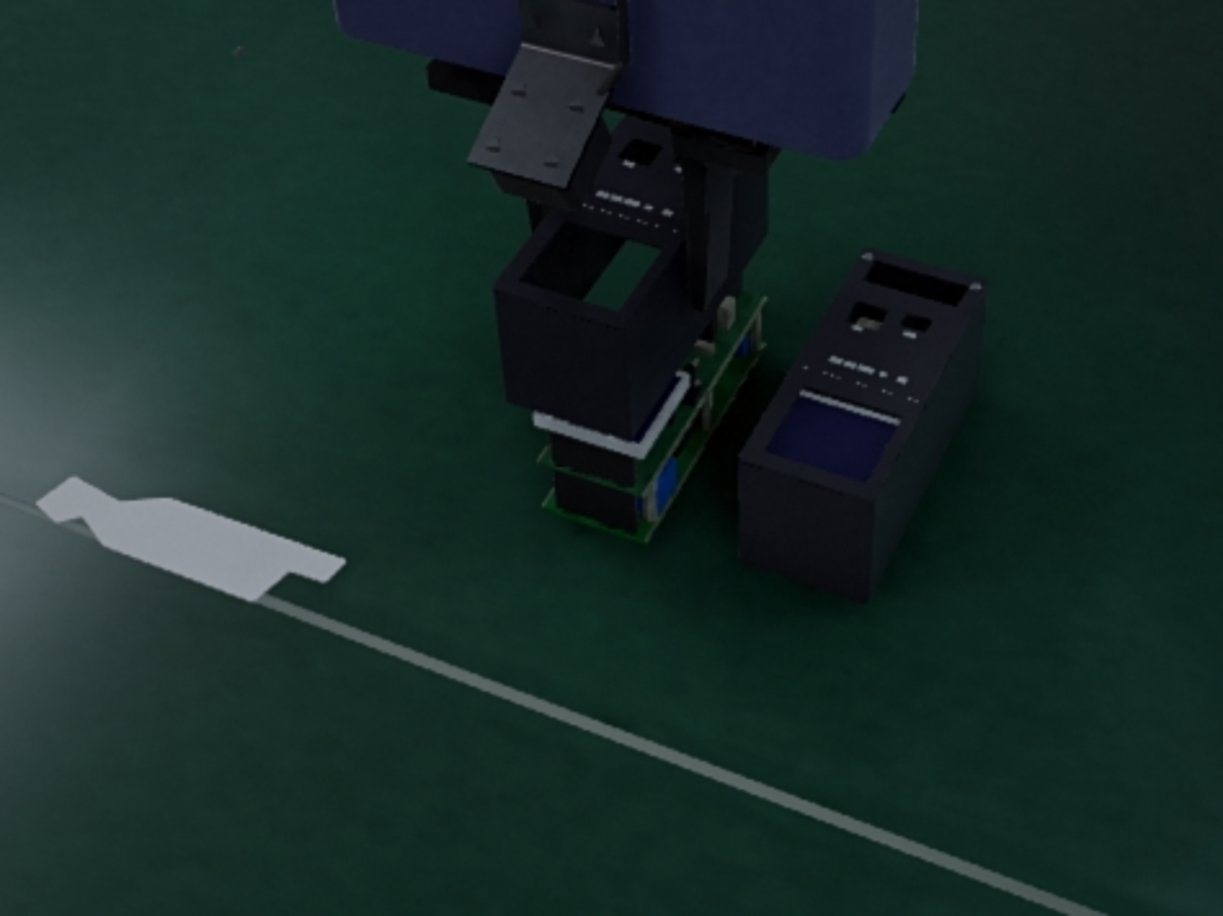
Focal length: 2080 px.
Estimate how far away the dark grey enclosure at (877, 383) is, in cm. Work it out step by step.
Actual span ≈ 10.5 cm
Edge pixels: (780, 574), (938, 265)
Span in pixels = √((938 - 780)² + (574 - 265)²) = 347 px
Depth = focal length × actual span / span in pixels = 2080 × 10.5 / 347 = 62.9 cm
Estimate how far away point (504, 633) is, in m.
0.581
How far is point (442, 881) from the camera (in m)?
0.523
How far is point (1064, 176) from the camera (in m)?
0.720
